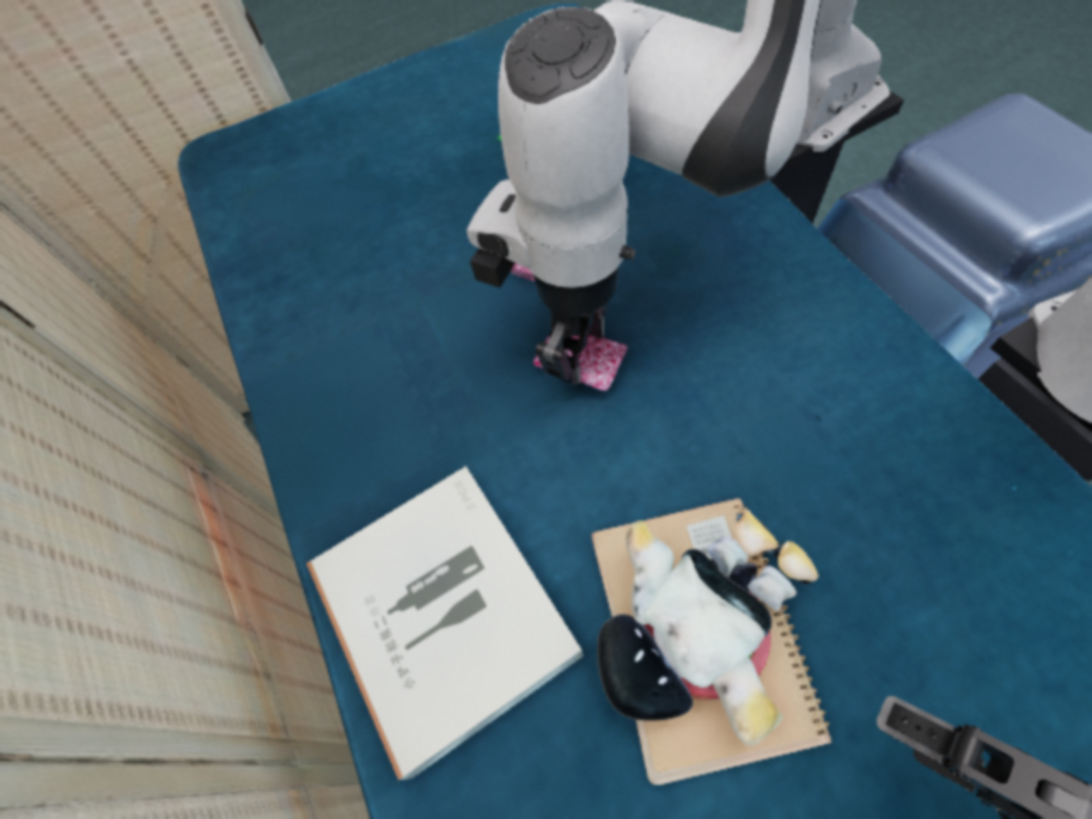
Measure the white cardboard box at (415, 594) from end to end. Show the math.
Actual size ≈ 20.5 cm
Endpoints: (371, 524), (493, 719)
Apparent size = √((493 - 371)² + (719 - 524)²) = 230 px
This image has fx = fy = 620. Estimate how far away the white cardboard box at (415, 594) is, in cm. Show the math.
Distance = focal length × actual size / apparent size = 620 × 20.5 / 230 = 55.3 cm
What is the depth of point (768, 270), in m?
0.73
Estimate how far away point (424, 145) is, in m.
0.90
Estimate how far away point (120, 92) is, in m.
0.91
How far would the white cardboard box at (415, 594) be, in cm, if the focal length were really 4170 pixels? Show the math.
Distance = focal length × actual size / apparent size = 4170 × 20.5 / 230 = 371.7 cm
